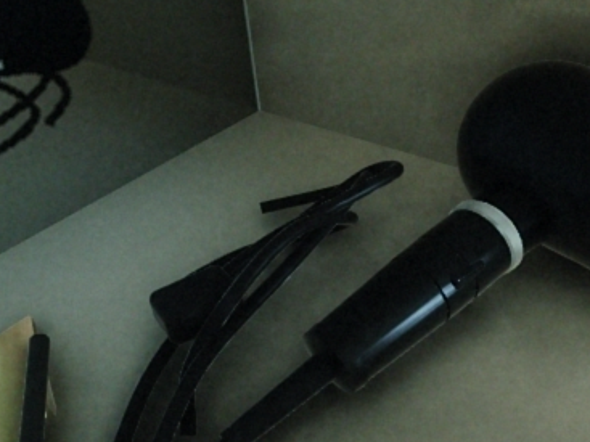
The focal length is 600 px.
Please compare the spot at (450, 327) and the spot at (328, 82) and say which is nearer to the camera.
the spot at (450, 327)
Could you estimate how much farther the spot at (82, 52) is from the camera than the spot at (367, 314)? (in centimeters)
around 11.0 cm
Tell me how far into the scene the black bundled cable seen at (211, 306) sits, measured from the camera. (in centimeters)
around 22.5 cm
